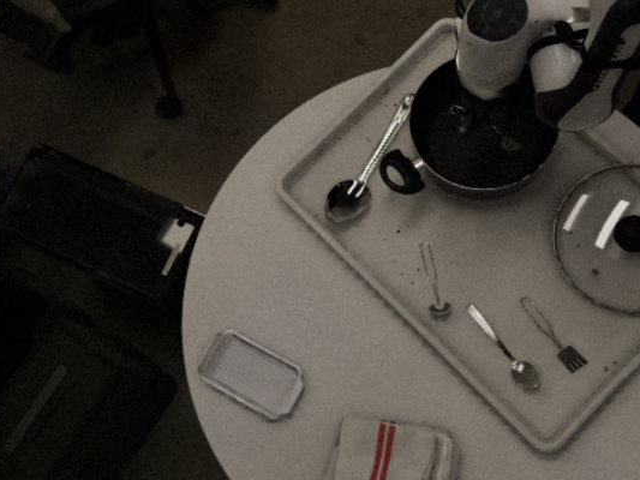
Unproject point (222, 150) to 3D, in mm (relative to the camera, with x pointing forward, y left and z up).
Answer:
(2256, 273, 252)

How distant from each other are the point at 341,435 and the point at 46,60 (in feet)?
5.34

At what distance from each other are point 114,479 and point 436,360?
43.22 inches

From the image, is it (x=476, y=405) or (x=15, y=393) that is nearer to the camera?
(x=476, y=405)

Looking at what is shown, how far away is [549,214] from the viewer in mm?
1334

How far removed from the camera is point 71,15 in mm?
1787

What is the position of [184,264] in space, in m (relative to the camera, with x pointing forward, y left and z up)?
(1.678, 0.284, -0.051)

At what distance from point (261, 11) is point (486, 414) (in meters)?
1.50

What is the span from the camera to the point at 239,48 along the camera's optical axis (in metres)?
2.33

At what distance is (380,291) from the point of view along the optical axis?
1324 millimetres

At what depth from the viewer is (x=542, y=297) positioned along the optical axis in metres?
1.30

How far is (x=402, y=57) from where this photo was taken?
1428 millimetres

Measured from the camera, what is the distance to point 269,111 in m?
2.26

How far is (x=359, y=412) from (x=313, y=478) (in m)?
0.13

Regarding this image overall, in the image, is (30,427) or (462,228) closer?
(462,228)

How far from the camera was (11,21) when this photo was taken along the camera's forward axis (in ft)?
8.17

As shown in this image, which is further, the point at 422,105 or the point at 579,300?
the point at 422,105
